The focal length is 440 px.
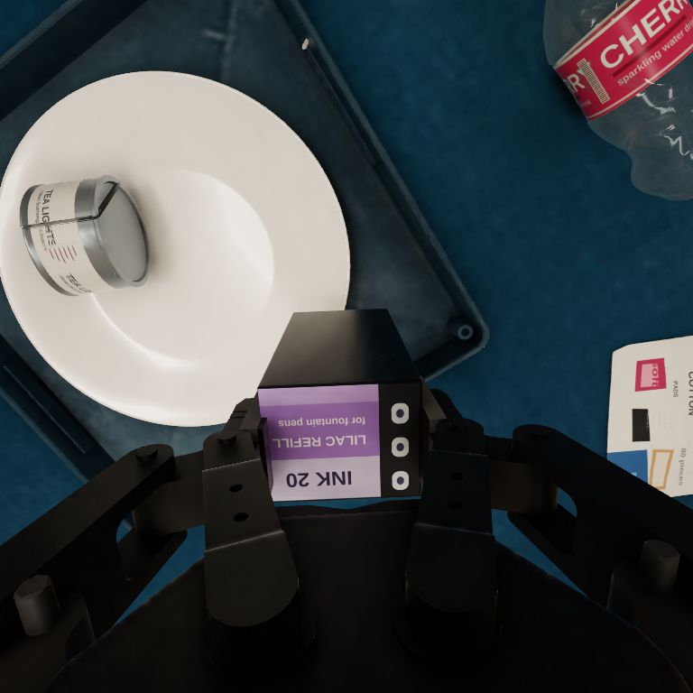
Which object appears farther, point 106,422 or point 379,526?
point 106,422

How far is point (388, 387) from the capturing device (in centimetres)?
12.4

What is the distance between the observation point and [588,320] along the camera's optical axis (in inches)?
12.02

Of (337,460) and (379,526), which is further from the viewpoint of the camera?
(337,460)

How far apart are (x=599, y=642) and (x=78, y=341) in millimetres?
303

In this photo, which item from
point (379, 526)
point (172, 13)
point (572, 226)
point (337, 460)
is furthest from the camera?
point (572, 226)

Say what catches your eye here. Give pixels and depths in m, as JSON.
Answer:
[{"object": "grey can", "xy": [100, 241], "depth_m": 0.212}]

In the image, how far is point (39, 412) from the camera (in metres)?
0.28

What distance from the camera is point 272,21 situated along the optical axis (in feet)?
0.81

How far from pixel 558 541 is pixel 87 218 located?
23.3 cm

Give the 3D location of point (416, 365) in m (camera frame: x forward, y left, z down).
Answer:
(0.297, -0.048, 0.013)

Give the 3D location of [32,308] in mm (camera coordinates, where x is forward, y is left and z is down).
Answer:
(267, 193, -24)

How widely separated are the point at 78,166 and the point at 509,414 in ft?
1.06

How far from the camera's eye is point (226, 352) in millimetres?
289

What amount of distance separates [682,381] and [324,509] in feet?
1.09

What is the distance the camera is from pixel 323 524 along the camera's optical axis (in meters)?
0.08

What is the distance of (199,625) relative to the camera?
0.06 metres

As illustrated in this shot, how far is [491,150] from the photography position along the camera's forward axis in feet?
0.90
